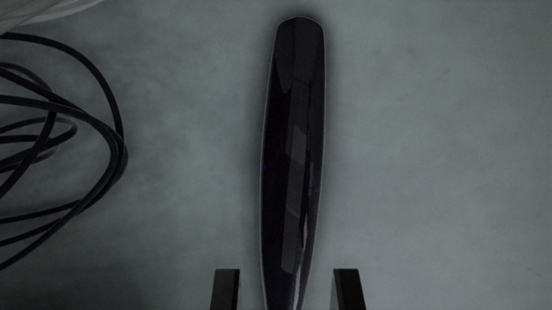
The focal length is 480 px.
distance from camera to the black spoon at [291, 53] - 4.9 inches.
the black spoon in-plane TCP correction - Right 0.1 inches / up 2.4 inches.
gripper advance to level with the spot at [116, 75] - 1.2 inches.
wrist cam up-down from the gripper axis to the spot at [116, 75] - Up 2.1 inches.
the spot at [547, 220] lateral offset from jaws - Right 3.5 inches.
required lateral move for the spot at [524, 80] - Right.
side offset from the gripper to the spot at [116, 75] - Left 1.9 inches.
